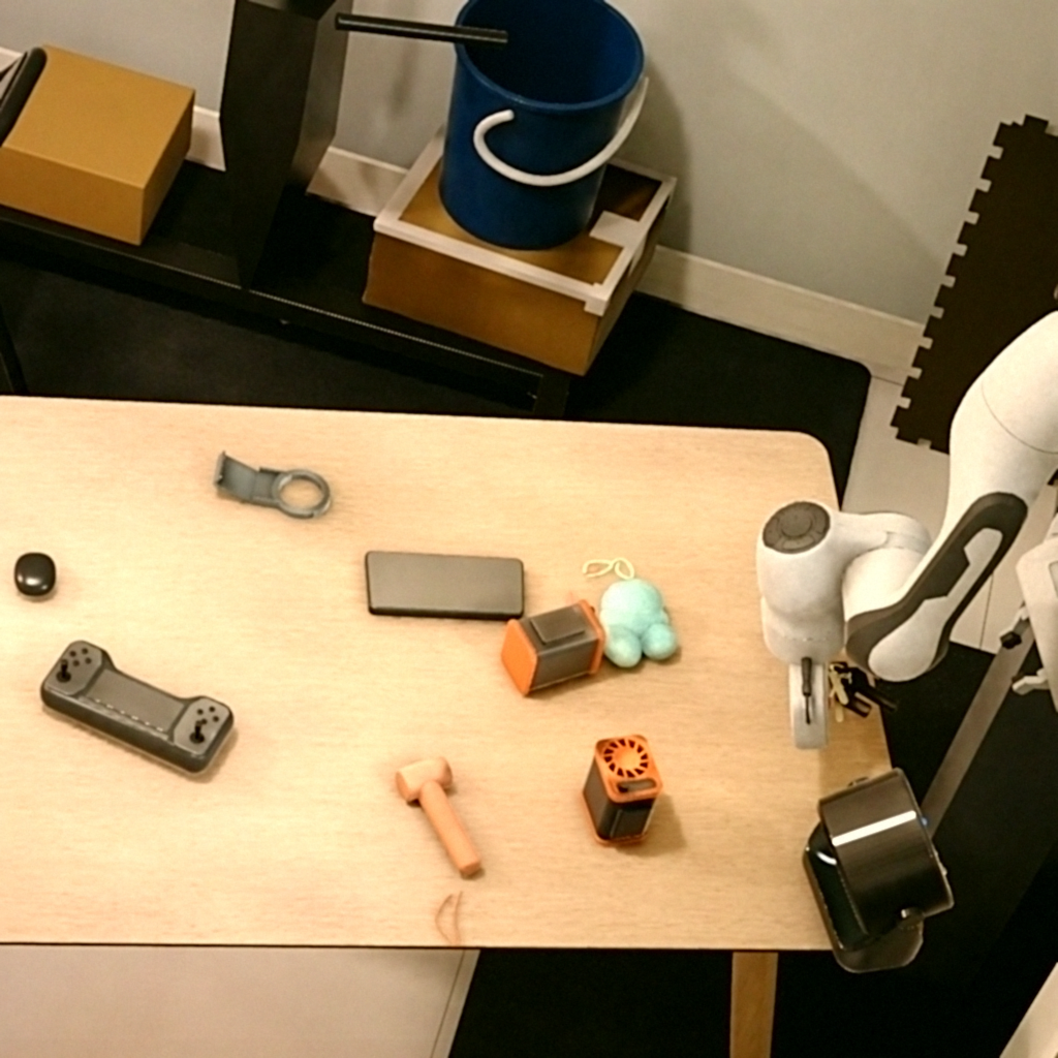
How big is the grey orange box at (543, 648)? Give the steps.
Actual span ~ 12.0 cm
Edge pixels: (501, 662), (604, 630)
Apparent span = sqrt((604 - 501)**2 + (662 - 630)**2) = 108 px
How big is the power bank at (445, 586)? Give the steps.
Actual span ~ 17.6 cm
Edge pixels: (364, 582), (523, 590)
Apparent span = sqrt((523 - 364)**2 + (590 - 582)**2) = 159 px
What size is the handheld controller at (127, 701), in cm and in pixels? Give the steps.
Actual span ~ 19.5 cm
Edge pixels: (51, 667), (222, 745)
Apparent span = sqrt((222 - 51)**2 + (745 - 667)**2) = 188 px
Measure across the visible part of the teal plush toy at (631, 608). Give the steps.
Actual span ~ 7.4 cm
Edge pixels: (600, 617), (663, 600)
Apparent span = sqrt((663 - 600)**2 + (617 - 600)**2) = 65 px
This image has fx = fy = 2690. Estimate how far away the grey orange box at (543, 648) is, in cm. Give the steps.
Depth = focal length * actual span / apparent span = 2690 * 12.0 / 108 = 298.9 cm
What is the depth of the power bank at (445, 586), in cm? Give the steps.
Depth = focal length * actual span / apparent span = 2690 * 17.6 / 159 = 297.8 cm
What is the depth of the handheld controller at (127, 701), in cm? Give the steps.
Depth = focal length * actual span / apparent span = 2690 * 19.5 / 188 = 279.0 cm
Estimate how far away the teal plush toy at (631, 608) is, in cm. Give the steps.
Depth = focal length * actual span / apparent span = 2690 * 7.4 / 65 = 306.2 cm
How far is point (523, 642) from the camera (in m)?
2.860
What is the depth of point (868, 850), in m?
2.650
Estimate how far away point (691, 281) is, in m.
4.372
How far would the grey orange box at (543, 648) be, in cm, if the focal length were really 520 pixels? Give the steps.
Depth = focal length * actual span / apparent span = 520 * 12.0 / 108 = 57.8 cm
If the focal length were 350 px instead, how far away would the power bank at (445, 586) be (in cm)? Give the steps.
Depth = focal length * actual span / apparent span = 350 * 17.6 / 159 = 38.7 cm
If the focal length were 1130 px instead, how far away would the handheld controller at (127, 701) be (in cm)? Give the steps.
Depth = focal length * actual span / apparent span = 1130 * 19.5 / 188 = 117.2 cm
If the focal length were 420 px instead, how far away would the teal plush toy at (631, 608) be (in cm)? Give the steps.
Depth = focal length * actual span / apparent span = 420 * 7.4 / 65 = 47.8 cm
